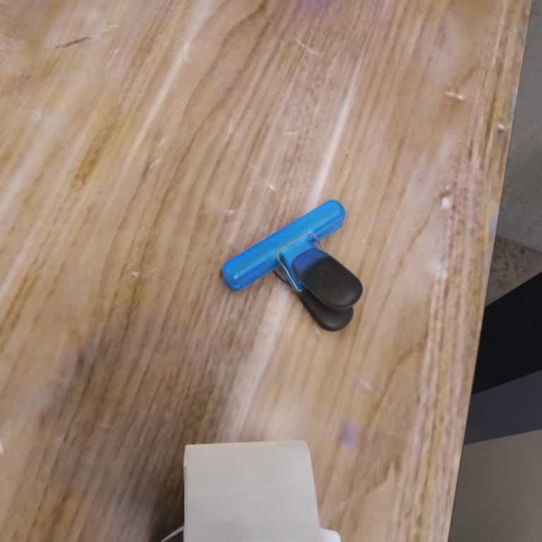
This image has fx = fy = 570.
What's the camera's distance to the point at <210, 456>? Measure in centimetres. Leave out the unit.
15.5
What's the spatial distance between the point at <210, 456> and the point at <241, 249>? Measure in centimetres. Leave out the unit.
17.0
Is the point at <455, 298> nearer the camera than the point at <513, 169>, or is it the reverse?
point at <455, 298>
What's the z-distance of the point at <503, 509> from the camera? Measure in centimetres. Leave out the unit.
115.0
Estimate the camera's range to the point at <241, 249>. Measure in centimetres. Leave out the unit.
31.4
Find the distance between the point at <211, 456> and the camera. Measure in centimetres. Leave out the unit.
15.5
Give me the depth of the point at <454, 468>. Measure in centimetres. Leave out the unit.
28.8
